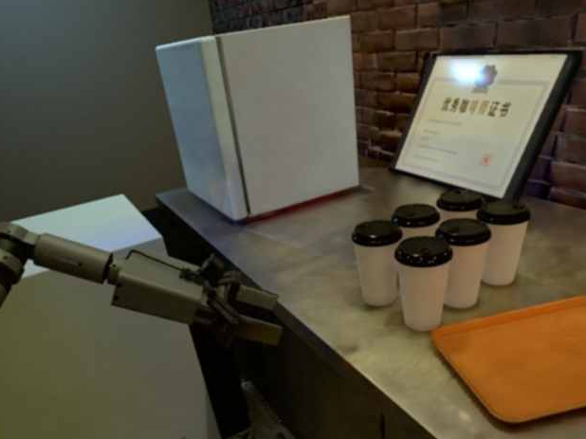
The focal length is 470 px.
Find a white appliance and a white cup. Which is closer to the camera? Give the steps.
White appliance: at (294, 122), depth ≈ 131.8 cm
White cup: at (429, 286), depth ≈ 74.3 cm
Comparison: 74.3 < 131.8
Closer: white cup
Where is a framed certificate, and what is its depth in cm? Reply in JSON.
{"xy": [497, 149], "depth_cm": 127.9}
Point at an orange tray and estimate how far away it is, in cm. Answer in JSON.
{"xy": [520, 351], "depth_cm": 71.6}
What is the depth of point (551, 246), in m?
1.008
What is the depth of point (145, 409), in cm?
147.6
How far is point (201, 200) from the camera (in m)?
1.612
